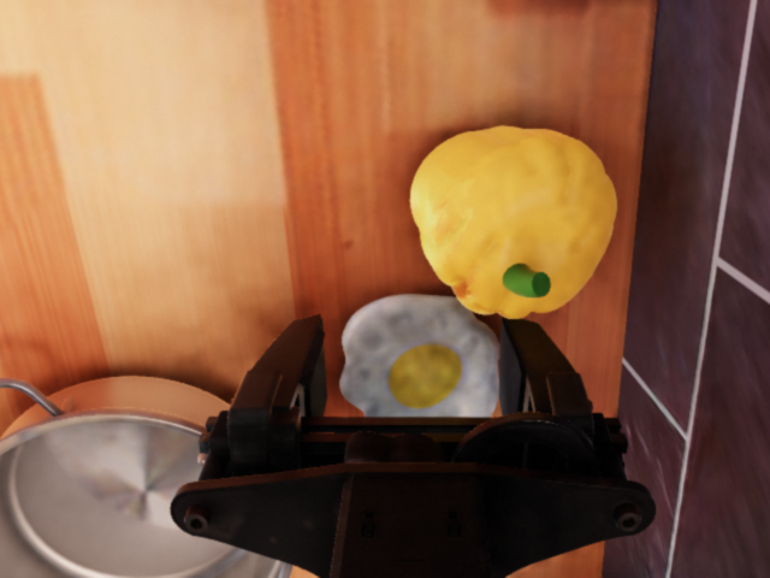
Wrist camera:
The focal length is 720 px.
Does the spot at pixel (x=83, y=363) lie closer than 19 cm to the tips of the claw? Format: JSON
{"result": true}
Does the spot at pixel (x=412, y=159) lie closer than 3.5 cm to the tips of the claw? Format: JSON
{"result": false}
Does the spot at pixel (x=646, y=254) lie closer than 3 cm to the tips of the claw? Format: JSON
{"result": false}
